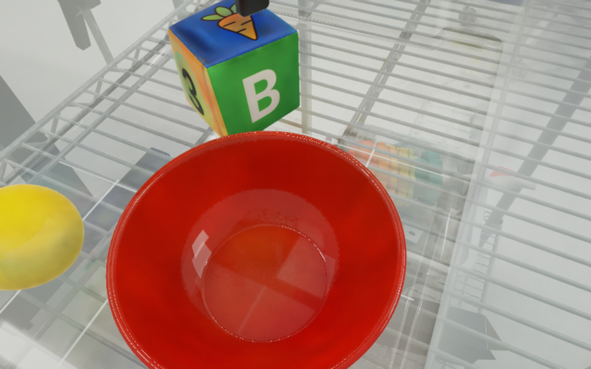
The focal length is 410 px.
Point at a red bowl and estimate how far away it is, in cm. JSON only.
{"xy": [229, 246], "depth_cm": 27.6}
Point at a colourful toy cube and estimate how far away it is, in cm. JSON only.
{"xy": [261, 58], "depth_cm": 29.6}
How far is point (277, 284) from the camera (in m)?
0.259
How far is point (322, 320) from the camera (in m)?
0.240
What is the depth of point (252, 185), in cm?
28.2
